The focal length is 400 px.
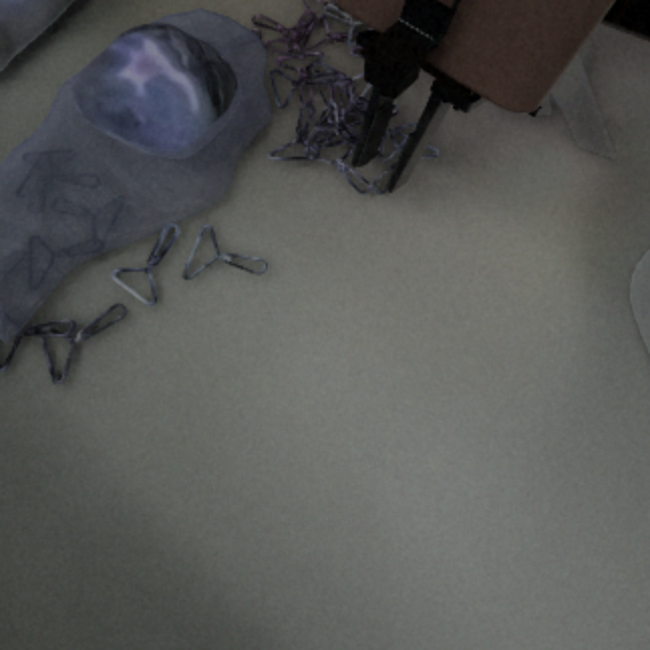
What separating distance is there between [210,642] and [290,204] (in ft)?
0.933

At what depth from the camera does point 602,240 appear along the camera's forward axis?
276 mm

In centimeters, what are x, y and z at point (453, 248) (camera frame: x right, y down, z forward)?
(10.6, -6.8, 29.3)

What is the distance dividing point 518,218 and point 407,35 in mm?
171

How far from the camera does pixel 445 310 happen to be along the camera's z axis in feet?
0.942

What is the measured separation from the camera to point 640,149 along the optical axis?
0.921ft

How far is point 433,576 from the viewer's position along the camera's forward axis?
10.48 inches

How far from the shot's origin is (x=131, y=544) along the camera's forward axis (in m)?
0.297

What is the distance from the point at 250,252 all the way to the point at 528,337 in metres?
0.219

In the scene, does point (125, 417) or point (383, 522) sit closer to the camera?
point (383, 522)

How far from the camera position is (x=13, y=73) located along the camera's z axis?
38.9 cm

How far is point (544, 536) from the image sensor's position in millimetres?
259

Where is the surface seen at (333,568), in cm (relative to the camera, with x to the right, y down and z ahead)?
(1.1, 13.5, 27.6)

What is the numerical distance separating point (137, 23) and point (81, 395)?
0.374m

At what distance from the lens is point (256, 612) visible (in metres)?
0.280

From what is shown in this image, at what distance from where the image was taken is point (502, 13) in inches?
6.01

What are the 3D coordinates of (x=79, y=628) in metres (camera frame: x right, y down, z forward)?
(-0.137, 0.164, 0.294)

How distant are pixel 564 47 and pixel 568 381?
209 millimetres

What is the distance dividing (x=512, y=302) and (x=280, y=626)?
24.6 cm

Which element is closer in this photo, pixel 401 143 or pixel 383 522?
pixel 383 522
